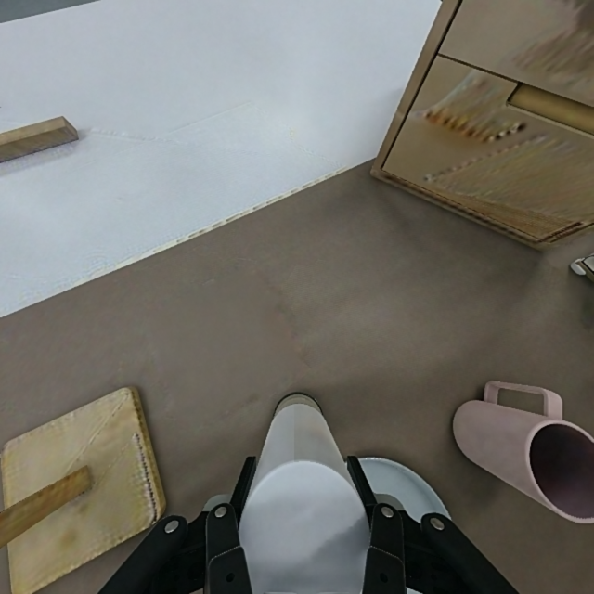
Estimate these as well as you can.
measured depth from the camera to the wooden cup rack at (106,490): 9.5 inches
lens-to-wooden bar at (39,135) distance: 14.9 inches
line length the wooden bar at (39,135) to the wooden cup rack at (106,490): 23.9 inches
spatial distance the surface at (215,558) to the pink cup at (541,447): 14.4 inches
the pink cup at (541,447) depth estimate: 9.3 inches
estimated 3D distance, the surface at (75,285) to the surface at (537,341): 28.9 inches
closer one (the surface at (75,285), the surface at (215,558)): the surface at (215,558)
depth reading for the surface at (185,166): 15.6 inches
